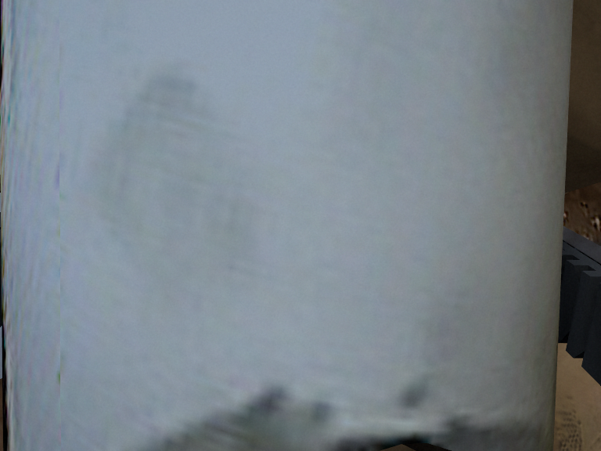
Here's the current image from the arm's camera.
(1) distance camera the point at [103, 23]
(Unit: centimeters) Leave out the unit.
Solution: 5
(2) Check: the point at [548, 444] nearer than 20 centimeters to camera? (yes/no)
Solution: yes
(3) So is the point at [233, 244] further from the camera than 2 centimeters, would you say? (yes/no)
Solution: yes
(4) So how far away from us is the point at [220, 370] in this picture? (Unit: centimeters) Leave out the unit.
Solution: 5
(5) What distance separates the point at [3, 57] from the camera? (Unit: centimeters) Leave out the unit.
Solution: 6
